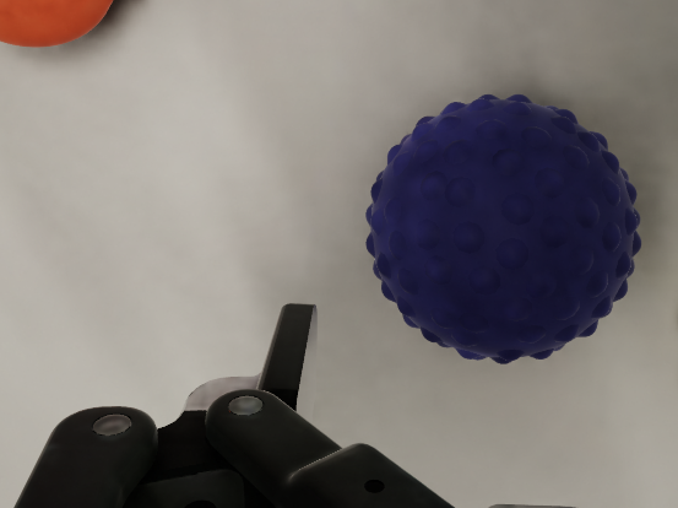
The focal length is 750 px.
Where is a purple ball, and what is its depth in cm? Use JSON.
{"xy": [538, 194], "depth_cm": 20.1}
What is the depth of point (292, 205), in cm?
28.6
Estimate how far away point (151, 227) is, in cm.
29.1
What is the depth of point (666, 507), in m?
0.331
